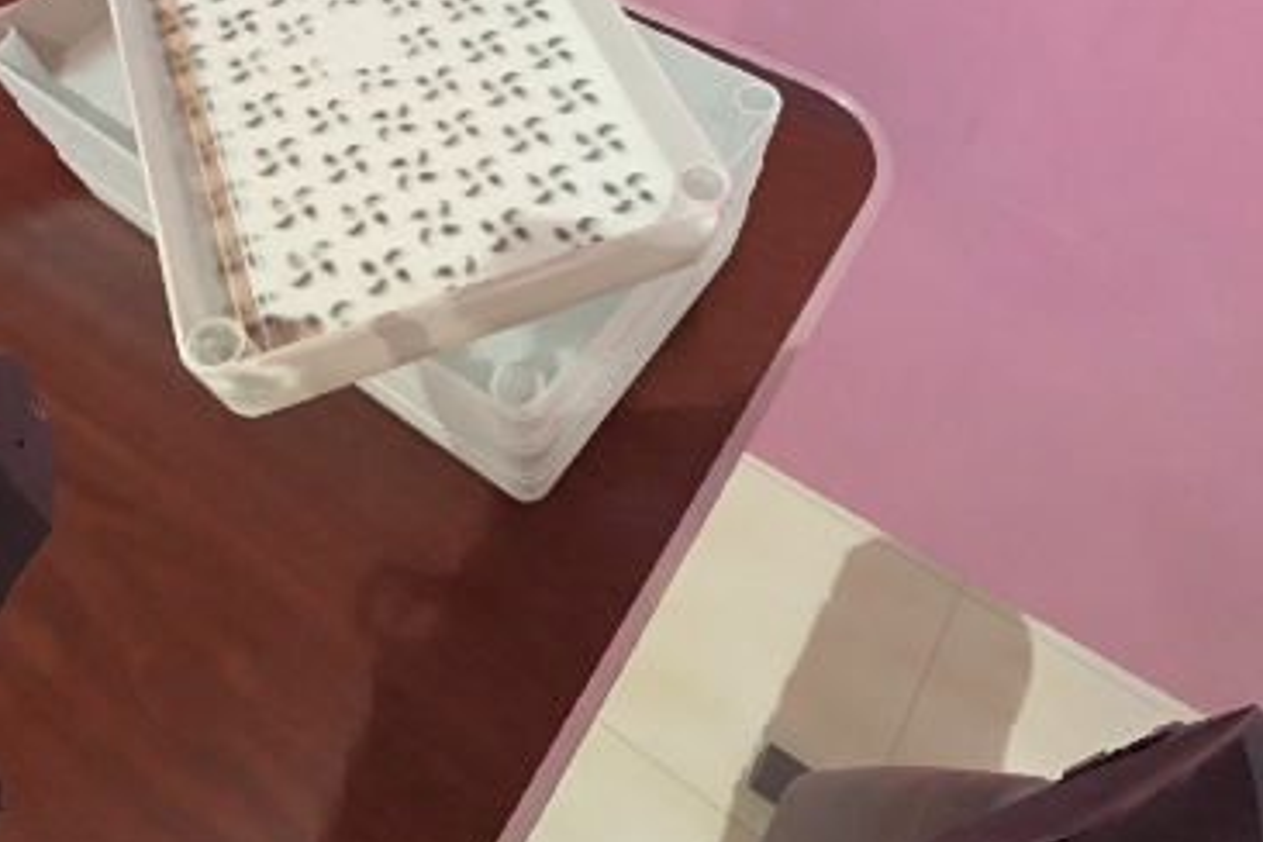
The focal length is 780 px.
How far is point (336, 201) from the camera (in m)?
0.290
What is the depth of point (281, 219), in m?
0.287
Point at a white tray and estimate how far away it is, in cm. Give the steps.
Location: (405, 143)
Edge pixels: (135, 124), (631, 22)
Apparent size = sqrt((631 - 135)^2 + (124 - 22)^2) = 506 px
True size: about 19.1 cm
Distance from the camera = focal length * true size / apparent size = 780 * 19.1 / 506 = 29.4 cm
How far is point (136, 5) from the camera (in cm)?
34.0
